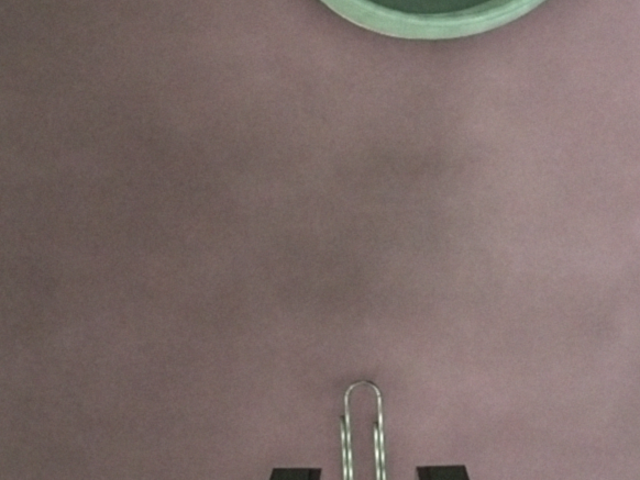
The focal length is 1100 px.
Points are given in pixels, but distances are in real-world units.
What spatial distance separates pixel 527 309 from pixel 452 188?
2.6 cm

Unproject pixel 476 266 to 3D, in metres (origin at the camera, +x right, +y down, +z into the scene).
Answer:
(0.028, 0.005, 0.196)

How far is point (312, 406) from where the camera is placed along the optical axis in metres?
0.202

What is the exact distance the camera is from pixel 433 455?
20.3 centimetres

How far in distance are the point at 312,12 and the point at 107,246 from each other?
5.5 cm

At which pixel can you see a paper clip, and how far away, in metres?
(378, 462), 0.201 metres

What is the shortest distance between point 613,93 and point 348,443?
3.09 inches

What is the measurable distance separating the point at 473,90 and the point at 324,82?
0.026 meters

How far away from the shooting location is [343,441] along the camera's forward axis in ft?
0.658

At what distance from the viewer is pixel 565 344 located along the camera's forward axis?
0.198 m

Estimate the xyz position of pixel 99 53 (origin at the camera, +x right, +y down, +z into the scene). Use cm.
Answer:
(-3.8, -3.3, 19.2)

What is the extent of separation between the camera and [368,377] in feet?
0.658

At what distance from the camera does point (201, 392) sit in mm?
202

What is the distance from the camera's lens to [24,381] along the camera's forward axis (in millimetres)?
203

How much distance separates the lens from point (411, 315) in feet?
0.650
